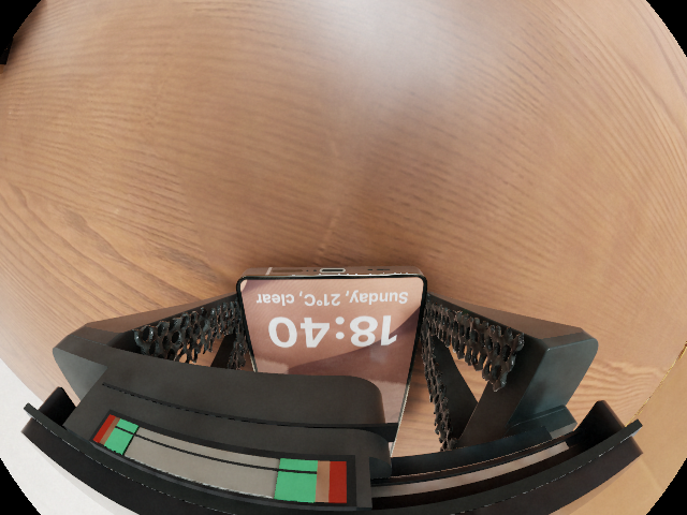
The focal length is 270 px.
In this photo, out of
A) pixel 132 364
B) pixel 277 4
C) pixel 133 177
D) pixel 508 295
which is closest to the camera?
pixel 132 364

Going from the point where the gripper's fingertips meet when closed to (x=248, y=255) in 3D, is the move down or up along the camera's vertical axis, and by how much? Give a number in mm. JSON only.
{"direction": "up", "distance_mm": 24}

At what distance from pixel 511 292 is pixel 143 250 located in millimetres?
175

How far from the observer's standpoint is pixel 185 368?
0.036 m

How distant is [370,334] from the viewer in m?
0.108

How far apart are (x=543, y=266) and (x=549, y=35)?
11.1 centimetres

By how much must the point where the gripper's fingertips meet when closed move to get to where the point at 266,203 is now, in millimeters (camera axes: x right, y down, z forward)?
(-24, -44, -16)

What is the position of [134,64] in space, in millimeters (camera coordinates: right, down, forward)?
(-92, -85, 74)

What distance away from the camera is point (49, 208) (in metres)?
0.095

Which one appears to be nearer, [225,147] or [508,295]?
[225,147]

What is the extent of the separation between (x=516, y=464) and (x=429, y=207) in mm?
88

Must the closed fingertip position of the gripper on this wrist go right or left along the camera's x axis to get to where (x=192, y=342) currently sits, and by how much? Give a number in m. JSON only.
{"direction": "left", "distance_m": 0.038}

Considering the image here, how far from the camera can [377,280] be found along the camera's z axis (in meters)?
0.099

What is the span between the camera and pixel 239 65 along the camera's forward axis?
7.9cm

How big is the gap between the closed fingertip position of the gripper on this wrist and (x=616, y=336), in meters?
0.219

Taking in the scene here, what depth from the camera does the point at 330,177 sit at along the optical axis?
95 mm

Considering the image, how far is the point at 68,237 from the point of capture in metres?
0.102

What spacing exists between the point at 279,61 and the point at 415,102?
5.1 centimetres

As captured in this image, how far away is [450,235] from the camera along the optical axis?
0.103 m

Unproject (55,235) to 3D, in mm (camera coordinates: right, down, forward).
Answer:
(-177, -14, 101)

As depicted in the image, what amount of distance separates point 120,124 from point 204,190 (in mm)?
57

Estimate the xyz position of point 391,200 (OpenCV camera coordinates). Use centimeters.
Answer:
(1.8, -2.1, 9.8)

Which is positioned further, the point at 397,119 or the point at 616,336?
the point at 616,336

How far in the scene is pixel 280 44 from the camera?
77 millimetres

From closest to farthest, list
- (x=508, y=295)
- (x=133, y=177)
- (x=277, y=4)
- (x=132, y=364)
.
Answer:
(x=132, y=364) < (x=277, y=4) < (x=133, y=177) < (x=508, y=295)

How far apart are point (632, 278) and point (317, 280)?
20.8 centimetres

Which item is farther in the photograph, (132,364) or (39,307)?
(39,307)
